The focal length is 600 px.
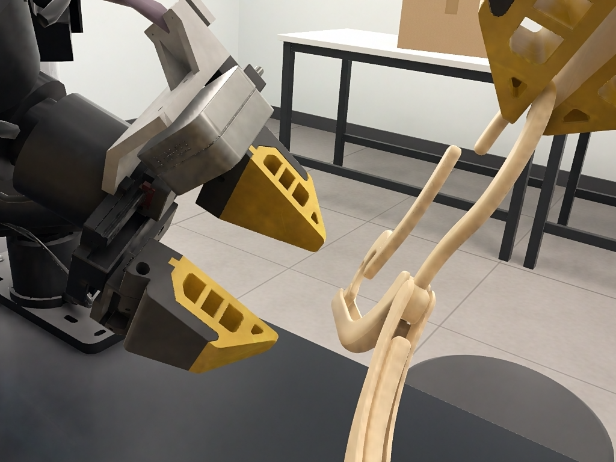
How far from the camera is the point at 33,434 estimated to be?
40.1cm

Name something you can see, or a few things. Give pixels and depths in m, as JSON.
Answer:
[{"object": "beige folding hanger", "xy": [416, 305], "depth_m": 0.174}]

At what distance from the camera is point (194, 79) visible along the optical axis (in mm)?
230

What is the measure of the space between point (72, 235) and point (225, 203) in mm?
244

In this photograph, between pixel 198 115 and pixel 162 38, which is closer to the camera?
pixel 198 115

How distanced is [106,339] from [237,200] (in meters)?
0.225

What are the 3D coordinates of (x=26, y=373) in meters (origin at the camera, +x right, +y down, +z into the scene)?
(-0.214, 0.108, 0.458)

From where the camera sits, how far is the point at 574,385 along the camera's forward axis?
170.1cm

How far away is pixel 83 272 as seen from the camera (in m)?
0.271

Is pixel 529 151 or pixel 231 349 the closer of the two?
pixel 529 151

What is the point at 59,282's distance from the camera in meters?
0.521

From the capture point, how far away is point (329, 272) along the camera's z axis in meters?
2.226

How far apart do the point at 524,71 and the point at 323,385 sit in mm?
355

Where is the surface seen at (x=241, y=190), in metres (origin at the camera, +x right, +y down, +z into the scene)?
(-0.036, -0.022, 0.327)

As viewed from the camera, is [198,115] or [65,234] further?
[65,234]

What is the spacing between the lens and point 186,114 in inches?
9.10

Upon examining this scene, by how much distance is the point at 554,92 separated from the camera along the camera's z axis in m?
0.159

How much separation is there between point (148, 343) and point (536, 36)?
0.667 ft
